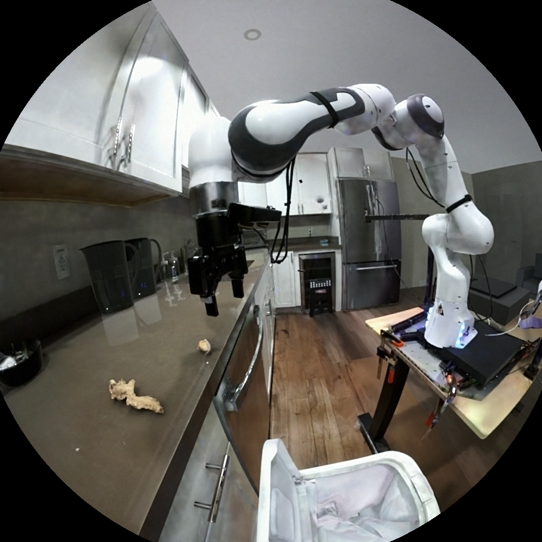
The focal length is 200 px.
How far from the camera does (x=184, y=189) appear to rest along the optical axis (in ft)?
3.63

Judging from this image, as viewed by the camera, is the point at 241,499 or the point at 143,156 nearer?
the point at 241,499

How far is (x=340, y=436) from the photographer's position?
2.811 ft

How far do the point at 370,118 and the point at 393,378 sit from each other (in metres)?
0.85

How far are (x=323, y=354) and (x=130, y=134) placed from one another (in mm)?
2006

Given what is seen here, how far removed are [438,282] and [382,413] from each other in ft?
2.13

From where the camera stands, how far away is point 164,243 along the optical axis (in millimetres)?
1213

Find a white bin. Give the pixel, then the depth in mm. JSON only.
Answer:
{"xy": [278, 467], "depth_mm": 260}

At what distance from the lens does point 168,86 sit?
580 mm

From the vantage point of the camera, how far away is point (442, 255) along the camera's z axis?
434mm

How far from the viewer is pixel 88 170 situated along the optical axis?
0.32 meters

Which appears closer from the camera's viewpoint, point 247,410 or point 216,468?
point 216,468

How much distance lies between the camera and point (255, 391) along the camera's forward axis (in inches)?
27.43

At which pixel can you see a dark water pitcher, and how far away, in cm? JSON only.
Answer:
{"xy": [102, 269], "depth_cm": 54.0}

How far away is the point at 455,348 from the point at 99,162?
1102 millimetres

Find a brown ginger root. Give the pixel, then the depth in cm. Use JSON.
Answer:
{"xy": [151, 403], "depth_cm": 19.8}

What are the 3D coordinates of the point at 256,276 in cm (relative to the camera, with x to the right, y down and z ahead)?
(-7.1, 2.6, 103.4)

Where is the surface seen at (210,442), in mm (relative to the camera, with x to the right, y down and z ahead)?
(-102, 292, 249)

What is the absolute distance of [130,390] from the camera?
0.671 feet

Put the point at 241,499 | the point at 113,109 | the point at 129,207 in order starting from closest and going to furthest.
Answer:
1. the point at 241,499
2. the point at 113,109
3. the point at 129,207
